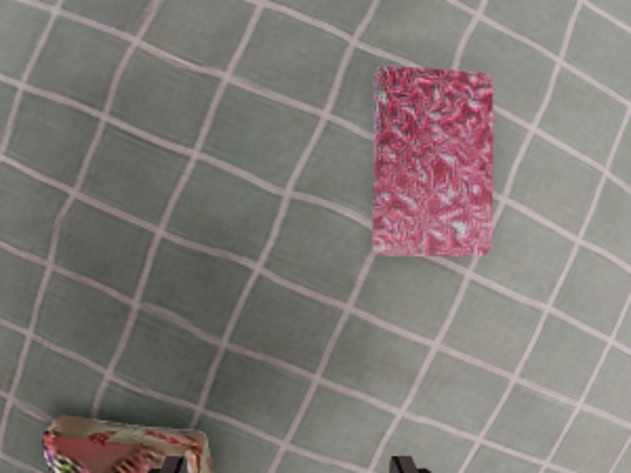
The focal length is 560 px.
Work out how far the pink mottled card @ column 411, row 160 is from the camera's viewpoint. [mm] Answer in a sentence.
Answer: It's 243 mm away.
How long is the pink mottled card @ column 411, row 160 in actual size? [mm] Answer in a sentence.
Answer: It comes to about 86 mm.
